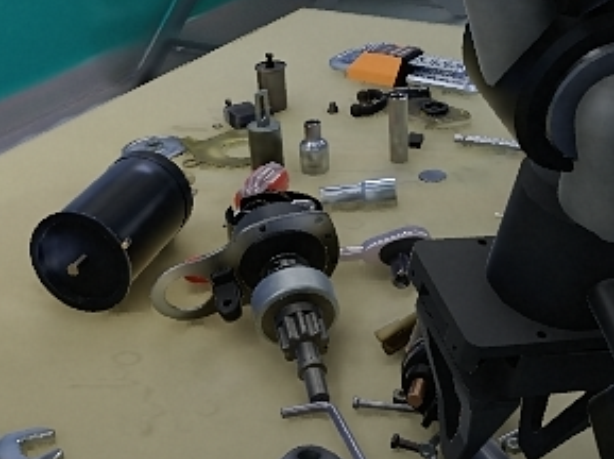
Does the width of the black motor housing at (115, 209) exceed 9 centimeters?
No.
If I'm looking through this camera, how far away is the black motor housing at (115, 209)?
68.8 centimeters.
